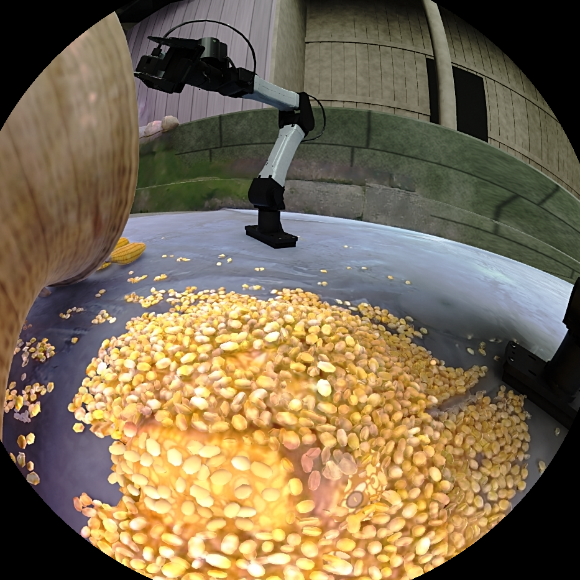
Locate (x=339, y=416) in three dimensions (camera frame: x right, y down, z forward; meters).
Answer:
(0.030, 0.076, 0.117)

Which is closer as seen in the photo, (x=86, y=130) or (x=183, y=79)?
(x=86, y=130)

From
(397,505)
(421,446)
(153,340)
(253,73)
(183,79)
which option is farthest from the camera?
(253,73)

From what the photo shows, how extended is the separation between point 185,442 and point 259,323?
4.08 inches

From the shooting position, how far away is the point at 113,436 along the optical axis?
0.101 meters

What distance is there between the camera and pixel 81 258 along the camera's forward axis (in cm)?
21.8

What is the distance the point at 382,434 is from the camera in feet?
0.373

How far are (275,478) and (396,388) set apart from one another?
12.0cm

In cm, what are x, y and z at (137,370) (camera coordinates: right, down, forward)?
(-11.1, 6.0, 12.7)

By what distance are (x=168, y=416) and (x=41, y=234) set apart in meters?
0.179

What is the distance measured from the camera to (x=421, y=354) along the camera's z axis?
0.209m

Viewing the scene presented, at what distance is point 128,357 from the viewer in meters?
0.134

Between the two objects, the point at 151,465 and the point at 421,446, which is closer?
the point at 151,465

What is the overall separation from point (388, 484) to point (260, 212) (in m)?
0.595

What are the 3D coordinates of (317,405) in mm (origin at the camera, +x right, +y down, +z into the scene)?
(17, 67, 117)

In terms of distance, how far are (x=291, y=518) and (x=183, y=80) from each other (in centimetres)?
52.5

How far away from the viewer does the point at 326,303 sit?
0.982ft

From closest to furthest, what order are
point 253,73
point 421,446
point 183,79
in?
point 421,446 < point 183,79 < point 253,73

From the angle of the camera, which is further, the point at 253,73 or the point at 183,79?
the point at 253,73

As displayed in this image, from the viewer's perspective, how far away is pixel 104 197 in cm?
20.0

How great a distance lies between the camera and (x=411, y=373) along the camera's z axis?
7.37 inches

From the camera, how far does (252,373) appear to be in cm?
13.2

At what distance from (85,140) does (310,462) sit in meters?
0.325
